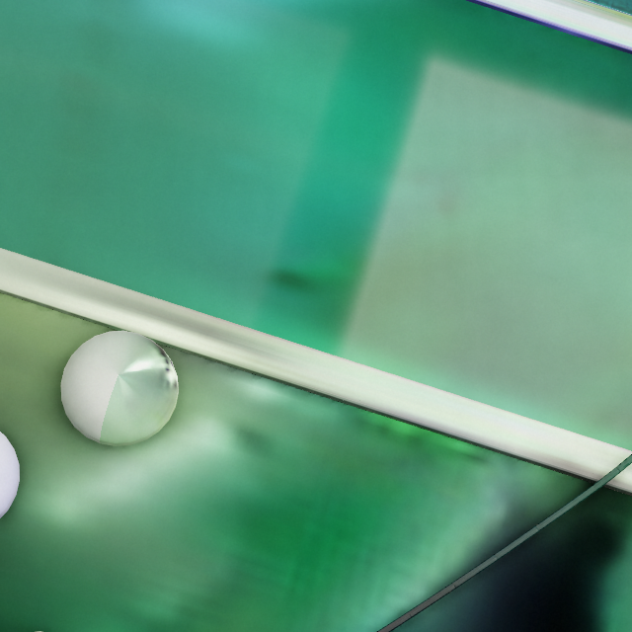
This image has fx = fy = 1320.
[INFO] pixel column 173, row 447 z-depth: 110.4 cm.
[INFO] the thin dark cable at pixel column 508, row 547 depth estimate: 110.0 cm.
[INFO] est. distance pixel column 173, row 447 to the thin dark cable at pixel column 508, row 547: 29.1 cm.
